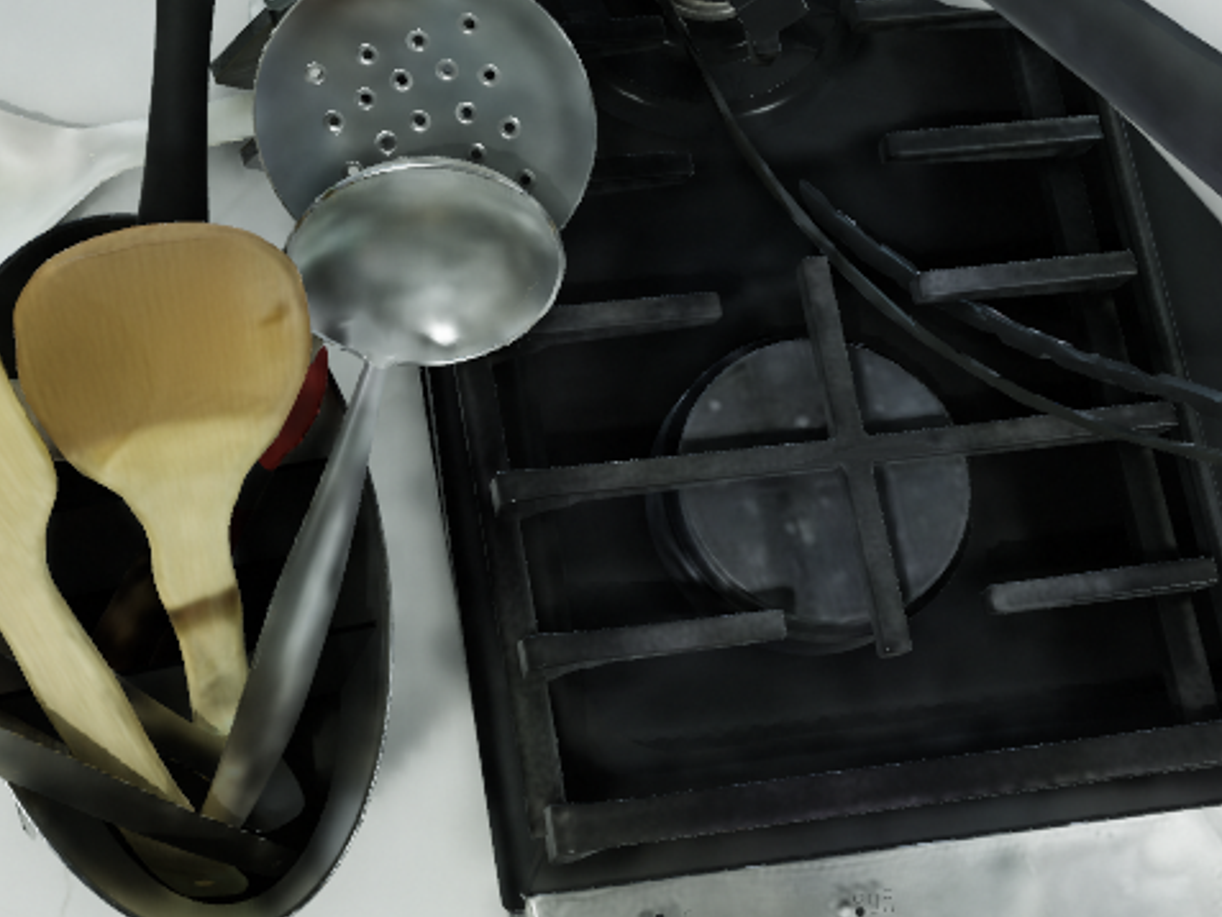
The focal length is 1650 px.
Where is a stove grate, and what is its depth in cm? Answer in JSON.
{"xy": [826, 792], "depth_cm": 56.0}
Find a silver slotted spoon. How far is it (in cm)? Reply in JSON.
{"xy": [518, 24], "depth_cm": 38.5}
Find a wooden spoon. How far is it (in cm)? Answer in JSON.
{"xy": [152, 334], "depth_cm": 33.1}
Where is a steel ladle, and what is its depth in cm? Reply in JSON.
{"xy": [400, 234], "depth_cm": 41.3}
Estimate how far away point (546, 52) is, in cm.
38.7
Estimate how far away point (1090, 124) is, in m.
0.632
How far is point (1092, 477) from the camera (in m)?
0.665
